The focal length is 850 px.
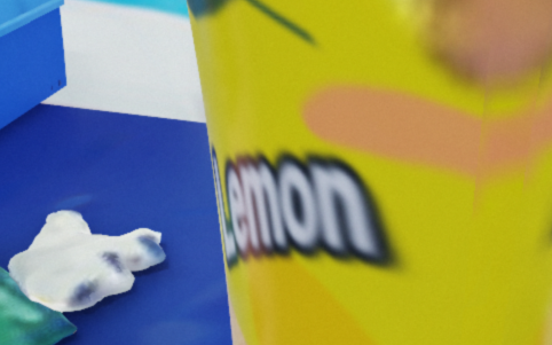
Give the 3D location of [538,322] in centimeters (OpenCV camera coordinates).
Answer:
(3.9, 2.2, 12.3)

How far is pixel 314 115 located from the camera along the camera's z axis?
10.4 cm

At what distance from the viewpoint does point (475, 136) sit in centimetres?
10.2

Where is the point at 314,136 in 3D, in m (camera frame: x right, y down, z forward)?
(0.005, -0.004, 0.106)

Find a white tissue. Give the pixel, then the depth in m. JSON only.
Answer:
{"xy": [55, 272], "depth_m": 0.286}

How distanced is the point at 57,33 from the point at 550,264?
0.370 metres

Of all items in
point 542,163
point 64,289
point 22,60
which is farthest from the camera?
point 22,60

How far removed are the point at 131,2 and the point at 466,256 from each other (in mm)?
382

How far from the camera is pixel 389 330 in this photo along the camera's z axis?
118 mm

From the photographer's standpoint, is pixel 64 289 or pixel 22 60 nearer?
pixel 64 289

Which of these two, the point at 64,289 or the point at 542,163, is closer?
the point at 542,163

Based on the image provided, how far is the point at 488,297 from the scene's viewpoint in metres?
0.115

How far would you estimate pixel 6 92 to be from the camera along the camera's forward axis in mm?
416

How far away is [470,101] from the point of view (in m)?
0.099

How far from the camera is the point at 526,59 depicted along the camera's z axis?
0.097 metres

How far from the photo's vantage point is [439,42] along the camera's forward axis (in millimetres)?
95

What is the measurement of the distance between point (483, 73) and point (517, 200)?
0.020 metres
